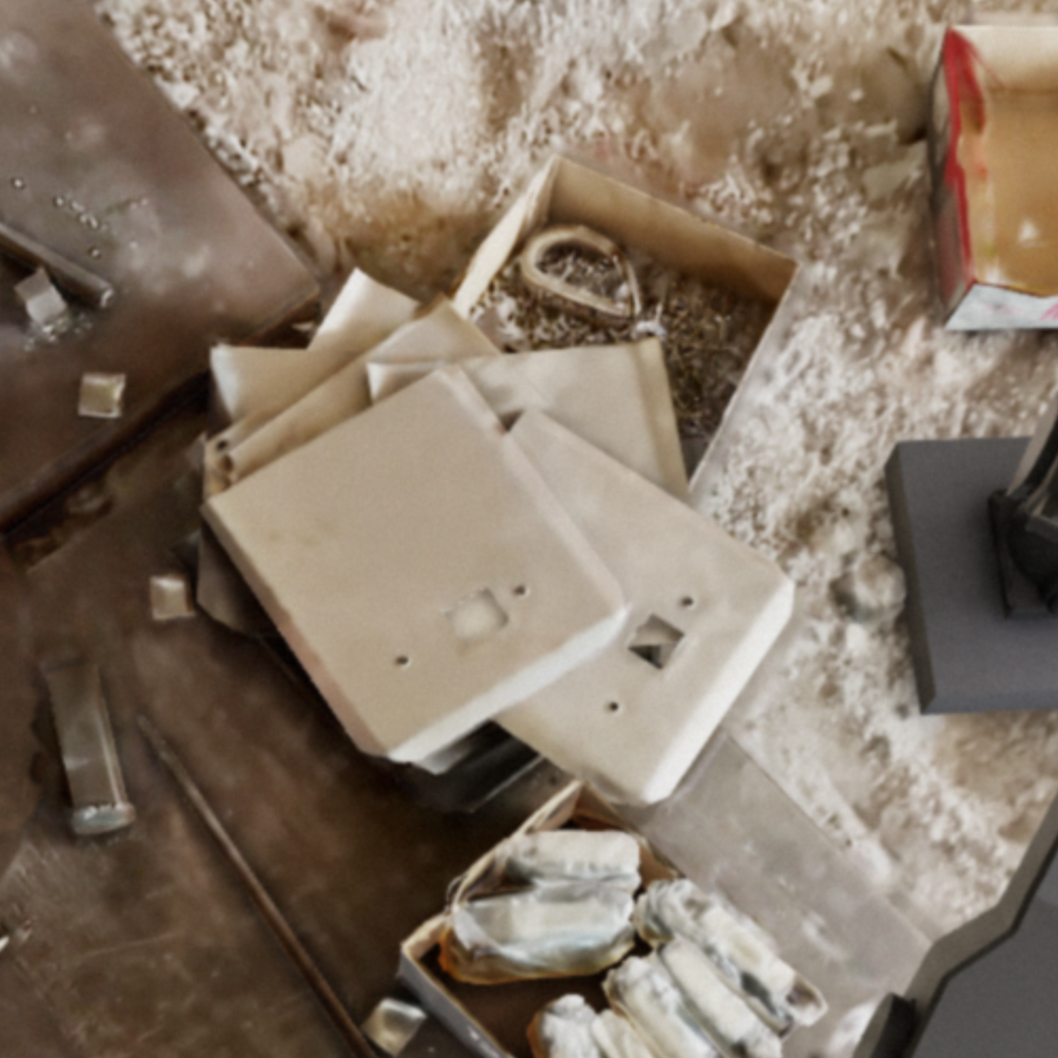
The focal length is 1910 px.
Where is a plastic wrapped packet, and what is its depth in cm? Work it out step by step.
Pixel: (589, 847)
Edges: (505, 858), (639, 864)
Apparent span = √((639 − 505)² + (864 − 858)²) = 134 px
Actual span ≈ 5.9 cm
Distance = focal length × actual span ÷ apparent span = 1910 × 5.9 ÷ 134 = 84.1 cm
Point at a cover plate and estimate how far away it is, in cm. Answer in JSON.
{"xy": [669, 561], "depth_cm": 91.1}
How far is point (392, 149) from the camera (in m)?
1.058
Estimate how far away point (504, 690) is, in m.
0.883
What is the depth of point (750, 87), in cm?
109.0
